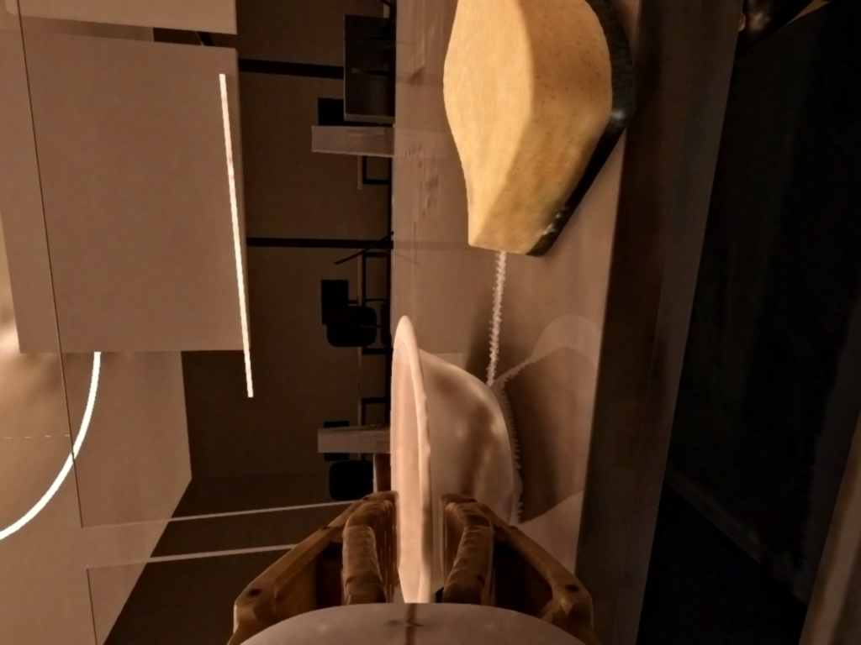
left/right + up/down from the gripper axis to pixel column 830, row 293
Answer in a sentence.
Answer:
It's 25.8 cm right and 8.9 cm up in the gripper's frame.
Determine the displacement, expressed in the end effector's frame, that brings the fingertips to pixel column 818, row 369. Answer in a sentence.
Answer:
Move the gripper 25.7 cm right, 4.0 cm up and 13.3 cm forward.
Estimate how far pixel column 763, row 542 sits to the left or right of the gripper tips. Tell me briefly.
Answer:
17.6 cm right, more or less.
